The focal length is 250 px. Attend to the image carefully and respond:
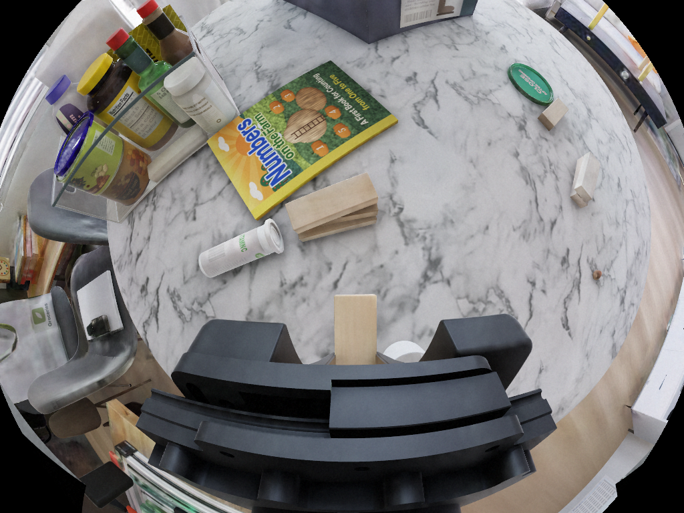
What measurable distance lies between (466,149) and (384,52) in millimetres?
187

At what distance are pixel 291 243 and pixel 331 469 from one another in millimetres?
231

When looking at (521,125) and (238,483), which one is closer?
(238,483)

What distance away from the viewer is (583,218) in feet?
0.729

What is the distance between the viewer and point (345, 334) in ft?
0.469

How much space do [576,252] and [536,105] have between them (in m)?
0.219

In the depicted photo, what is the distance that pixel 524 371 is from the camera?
0.694 ft

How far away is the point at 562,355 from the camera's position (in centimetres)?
20.7

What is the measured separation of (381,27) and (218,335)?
405 millimetres

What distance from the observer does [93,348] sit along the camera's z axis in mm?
582

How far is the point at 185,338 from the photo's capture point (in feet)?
0.811

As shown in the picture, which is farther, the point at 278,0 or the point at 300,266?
the point at 278,0

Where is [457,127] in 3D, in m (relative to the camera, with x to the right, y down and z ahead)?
(0.137, -0.152, 0.249)

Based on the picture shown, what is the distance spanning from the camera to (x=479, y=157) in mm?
243

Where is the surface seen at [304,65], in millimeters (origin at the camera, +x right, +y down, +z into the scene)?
(-51, -264, 277)

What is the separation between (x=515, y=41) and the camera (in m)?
0.261

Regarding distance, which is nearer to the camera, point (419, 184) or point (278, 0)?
point (419, 184)
